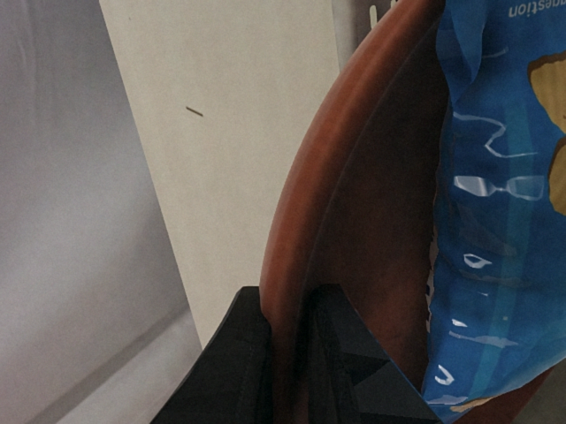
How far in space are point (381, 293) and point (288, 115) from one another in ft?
0.53

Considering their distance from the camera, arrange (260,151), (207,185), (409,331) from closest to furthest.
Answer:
(409,331)
(260,151)
(207,185)

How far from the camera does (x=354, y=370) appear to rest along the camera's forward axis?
0.07 m

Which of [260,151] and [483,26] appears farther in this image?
[260,151]

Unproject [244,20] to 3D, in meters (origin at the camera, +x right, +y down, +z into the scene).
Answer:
(-0.018, -0.090, 0.247)

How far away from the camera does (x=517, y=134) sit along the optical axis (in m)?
0.08

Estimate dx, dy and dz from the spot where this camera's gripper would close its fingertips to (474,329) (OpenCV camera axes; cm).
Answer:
(3.6, 0.0, 0.5)

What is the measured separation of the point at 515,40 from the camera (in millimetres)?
76

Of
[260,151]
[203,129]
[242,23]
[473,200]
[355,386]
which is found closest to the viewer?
[355,386]

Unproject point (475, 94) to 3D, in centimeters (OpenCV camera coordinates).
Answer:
(2.9, -1.8, 7.8)

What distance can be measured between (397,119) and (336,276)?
0.102 ft

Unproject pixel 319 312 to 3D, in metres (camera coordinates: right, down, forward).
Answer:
(0.006, 0.016, 0.082)

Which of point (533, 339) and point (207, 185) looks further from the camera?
point (207, 185)

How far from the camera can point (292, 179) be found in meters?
0.08

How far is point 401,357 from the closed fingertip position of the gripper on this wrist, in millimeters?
41

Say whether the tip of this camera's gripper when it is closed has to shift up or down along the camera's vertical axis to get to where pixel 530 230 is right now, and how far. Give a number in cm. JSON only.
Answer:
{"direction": "up", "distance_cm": 2.0}

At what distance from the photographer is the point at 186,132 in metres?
0.32

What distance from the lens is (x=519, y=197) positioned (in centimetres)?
8.3

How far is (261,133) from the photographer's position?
0.28 m

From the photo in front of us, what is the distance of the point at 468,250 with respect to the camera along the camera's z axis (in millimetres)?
95

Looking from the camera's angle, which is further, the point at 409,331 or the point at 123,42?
the point at 123,42

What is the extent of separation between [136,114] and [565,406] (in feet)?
0.96

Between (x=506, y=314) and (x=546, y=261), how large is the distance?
0.01 m

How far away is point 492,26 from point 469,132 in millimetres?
16

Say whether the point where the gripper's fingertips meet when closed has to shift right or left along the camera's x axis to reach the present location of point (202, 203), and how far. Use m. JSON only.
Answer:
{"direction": "left", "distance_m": 0.056}

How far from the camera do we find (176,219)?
0.39 m
